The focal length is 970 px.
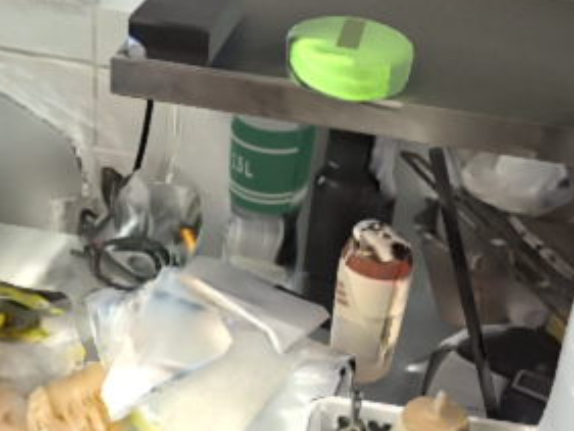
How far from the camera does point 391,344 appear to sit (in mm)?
989

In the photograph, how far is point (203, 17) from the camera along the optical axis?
0.724m

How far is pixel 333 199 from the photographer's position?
100.0 cm

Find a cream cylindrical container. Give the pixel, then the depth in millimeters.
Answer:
[376, 286], 938 millimeters

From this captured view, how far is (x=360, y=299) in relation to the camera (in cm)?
94.9

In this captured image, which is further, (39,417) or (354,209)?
(354,209)

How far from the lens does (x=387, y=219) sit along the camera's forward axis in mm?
1021

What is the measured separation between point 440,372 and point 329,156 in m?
0.246

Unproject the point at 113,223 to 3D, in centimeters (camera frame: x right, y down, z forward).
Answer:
(-18.9, 0.8, 107.5)

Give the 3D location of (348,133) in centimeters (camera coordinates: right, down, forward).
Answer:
(6.3, -8.4, 98.9)

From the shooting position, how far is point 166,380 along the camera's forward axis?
0.910 m

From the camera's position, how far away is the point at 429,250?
105.6 centimetres

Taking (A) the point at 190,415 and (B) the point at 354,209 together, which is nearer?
(A) the point at 190,415

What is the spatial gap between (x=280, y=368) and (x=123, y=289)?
193 millimetres

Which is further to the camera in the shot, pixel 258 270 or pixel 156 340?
pixel 258 270

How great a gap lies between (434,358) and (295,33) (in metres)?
0.434

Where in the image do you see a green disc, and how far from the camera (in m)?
[315, 58], 0.681 m

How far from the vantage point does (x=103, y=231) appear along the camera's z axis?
3.530 feet

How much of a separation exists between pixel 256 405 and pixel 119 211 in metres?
0.282
